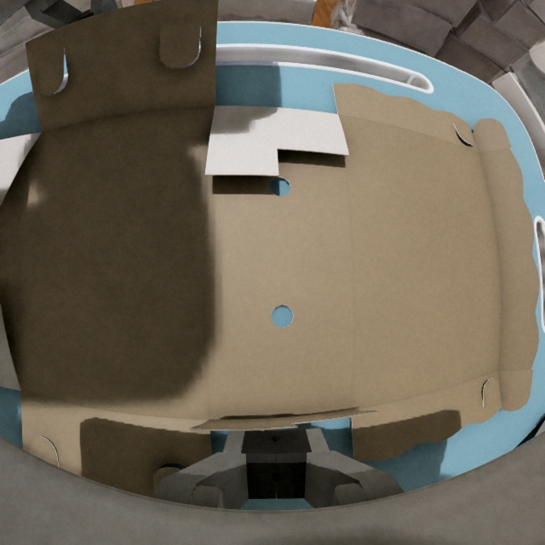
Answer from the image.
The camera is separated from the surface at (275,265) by 117 millimetres.
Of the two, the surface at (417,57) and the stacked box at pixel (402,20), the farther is the stacked box at pixel (402,20).
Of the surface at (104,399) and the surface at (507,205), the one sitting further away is the surface at (507,205).
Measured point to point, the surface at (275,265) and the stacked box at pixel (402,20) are 383 millimetres apart.
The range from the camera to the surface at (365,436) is 110 millimetres.
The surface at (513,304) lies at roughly 127 millimetres from the camera.
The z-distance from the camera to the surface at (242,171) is 107 millimetres.
